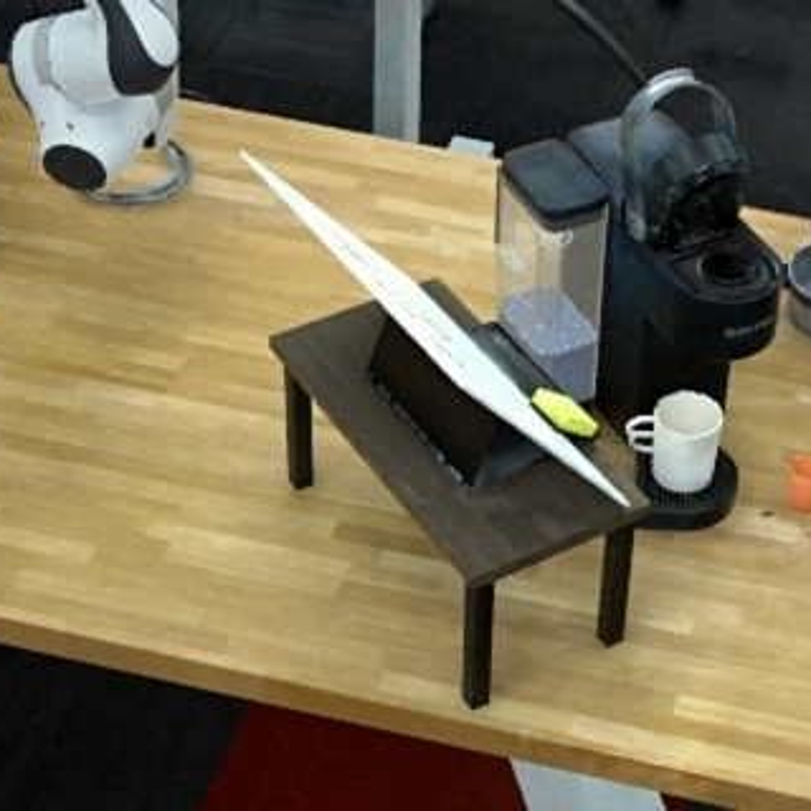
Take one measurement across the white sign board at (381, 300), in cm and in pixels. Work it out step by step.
Actual size ≈ 40.6 cm
Endpoints: (241, 153), (535, 463)
Size in the image = √((535 − 241)² + (463 − 153)²) = 427 px
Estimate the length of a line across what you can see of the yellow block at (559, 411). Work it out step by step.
Actual size ≈ 6.7 cm
Endpoints: (538, 390), (587, 439)
Size in the image = √((587 − 538)² + (439 − 390)²) = 69 px
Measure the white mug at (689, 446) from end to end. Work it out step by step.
Actual size ≈ 9.6 cm
Endpoints: (658, 402), (711, 476)
Size in the image = √((711 − 658)² + (476 − 402)²) = 91 px
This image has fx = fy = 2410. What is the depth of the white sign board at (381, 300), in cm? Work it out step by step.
Depth = focal length × actual size ÷ size in the image = 2410 × 40.6 ÷ 427 = 229.1 cm
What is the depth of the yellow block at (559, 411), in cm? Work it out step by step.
Depth = focal length × actual size ÷ size in the image = 2410 × 6.7 ÷ 69 = 234.0 cm
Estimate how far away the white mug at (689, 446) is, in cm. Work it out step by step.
Depth = focal length × actual size ÷ size in the image = 2410 × 9.6 ÷ 91 = 254.2 cm
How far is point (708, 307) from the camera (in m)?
2.42
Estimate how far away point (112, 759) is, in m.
3.22
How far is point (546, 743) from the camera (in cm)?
233.0
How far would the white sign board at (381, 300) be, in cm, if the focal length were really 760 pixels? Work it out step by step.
Depth = focal length × actual size ÷ size in the image = 760 × 40.6 ÷ 427 = 72.3 cm
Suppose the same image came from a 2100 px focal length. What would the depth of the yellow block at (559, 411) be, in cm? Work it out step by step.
Depth = focal length × actual size ÷ size in the image = 2100 × 6.7 ÷ 69 = 203.9 cm
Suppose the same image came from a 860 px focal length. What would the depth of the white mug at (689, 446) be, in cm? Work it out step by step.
Depth = focal length × actual size ÷ size in the image = 860 × 9.6 ÷ 91 = 90.7 cm
